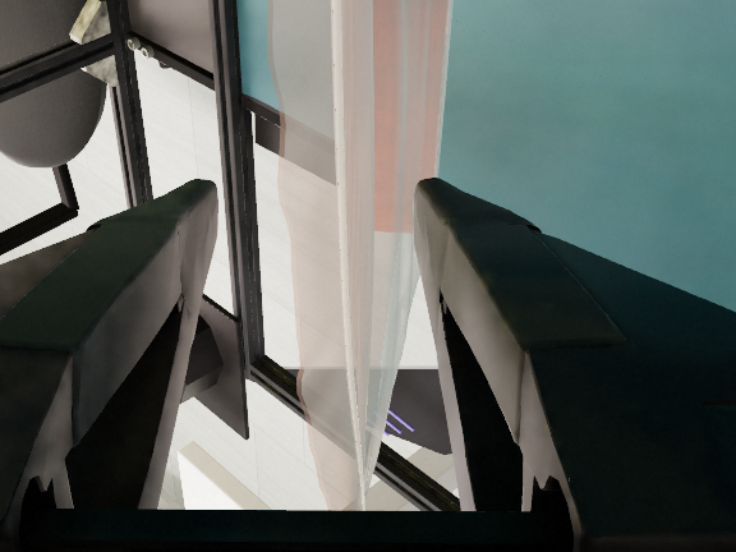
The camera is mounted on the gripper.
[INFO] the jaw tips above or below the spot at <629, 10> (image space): below
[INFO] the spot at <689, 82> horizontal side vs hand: right
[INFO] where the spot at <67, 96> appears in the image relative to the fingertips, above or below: above
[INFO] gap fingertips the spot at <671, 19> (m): 0.407
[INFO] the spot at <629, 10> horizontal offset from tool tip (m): 0.158 right
